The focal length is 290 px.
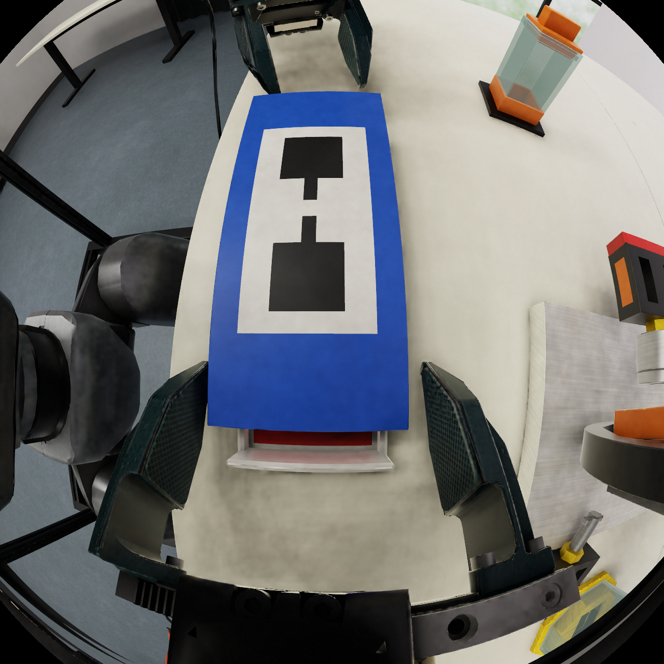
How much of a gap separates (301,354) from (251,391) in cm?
1.9

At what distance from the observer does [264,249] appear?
9.5cm

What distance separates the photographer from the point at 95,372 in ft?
0.595

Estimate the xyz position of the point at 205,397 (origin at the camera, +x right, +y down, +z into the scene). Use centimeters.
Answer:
(-4.6, 2.4, 9.8)

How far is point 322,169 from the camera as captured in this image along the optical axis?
10.1 centimetres

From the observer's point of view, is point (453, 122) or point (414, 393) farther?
point (453, 122)

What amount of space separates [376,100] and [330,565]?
0.217 metres

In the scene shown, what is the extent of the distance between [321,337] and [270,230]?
41 mm

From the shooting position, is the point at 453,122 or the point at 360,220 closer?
the point at 360,220

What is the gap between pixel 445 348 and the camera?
0.120 metres

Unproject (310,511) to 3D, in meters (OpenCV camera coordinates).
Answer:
(-0.009, 0.076, 0.108)

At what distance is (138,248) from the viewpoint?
227mm

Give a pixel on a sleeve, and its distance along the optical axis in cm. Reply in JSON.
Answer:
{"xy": [322, 157], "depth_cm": 10.2}

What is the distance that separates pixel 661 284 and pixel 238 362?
0.186 meters

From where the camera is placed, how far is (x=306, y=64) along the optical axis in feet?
0.510

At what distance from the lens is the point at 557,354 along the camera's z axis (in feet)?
0.348

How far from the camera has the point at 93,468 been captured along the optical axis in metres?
0.198

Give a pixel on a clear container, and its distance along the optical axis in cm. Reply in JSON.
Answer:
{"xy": [526, 85], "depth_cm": 11.4}

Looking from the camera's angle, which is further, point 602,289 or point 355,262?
point 602,289
